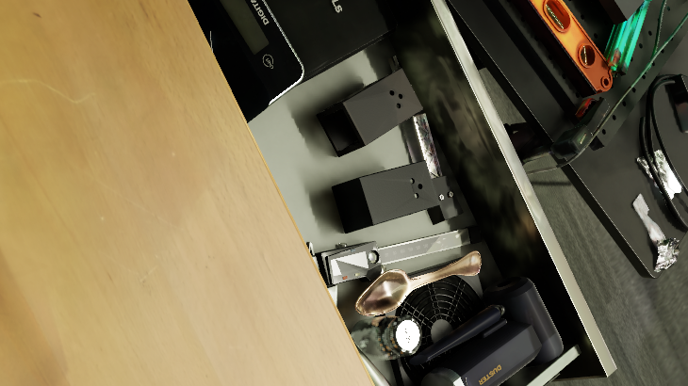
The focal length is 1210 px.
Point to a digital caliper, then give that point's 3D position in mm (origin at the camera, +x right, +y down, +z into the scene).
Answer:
[335, 269], at (-7, 68, 1066)

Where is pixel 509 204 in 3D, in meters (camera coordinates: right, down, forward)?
(0.159, 0.011, 1.155)

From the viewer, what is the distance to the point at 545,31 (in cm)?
123.4

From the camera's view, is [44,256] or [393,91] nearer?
[44,256]

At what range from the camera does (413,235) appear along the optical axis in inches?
45.03

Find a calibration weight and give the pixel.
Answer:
[391,337]

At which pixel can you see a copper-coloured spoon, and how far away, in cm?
(393, 294), 109.7 cm

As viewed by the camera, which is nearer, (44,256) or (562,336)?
(44,256)

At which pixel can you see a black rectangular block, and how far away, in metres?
(362,209), 1.070 metres

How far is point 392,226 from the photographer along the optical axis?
1.131m

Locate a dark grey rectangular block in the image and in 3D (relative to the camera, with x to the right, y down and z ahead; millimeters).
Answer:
[336,120], at (-7, -67, 1113)

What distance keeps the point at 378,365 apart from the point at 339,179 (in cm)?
17.3

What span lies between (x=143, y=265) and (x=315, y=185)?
305mm

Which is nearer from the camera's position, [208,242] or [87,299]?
[87,299]

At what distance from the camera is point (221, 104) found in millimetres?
870

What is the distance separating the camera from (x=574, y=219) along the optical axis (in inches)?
95.67

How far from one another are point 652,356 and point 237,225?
1.806 meters

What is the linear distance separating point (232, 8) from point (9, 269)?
0.358 m

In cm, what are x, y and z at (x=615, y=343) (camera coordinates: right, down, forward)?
(54.9, 30.3, 242.9)

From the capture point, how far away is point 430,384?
3.552 ft

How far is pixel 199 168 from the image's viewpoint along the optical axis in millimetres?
848

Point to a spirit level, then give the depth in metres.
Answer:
(583,69), 1.250 metres

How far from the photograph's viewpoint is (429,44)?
44.99 inches
